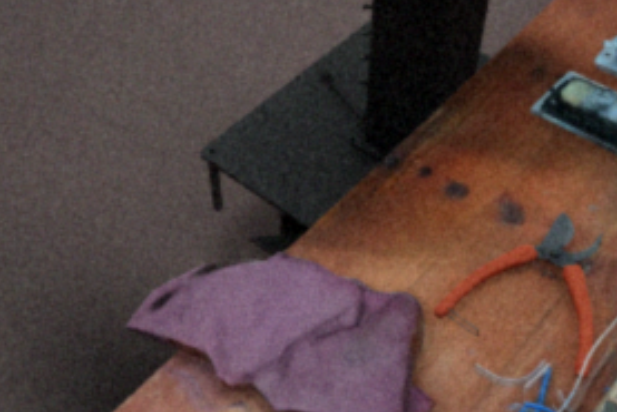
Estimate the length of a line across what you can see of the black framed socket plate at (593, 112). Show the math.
True size ≈ 6.3 cm
Edge pixels: (586, 139), (611, 89)
Size in the image = √((611 − 586)² + (139 − 89)²) = 56 px
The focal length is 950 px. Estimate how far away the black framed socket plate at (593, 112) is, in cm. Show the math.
Distance = focal length × true size / size in the image = 950 × 6.3 / 56 = 106.9 cm
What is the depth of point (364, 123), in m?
1.80
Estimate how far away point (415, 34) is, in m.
1.49
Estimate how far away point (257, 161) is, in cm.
175.8
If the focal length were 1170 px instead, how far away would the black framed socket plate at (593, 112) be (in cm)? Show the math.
Distance = focal length × true size / size in the image = 1170 × 6.3 / 56 = 131.6 cm
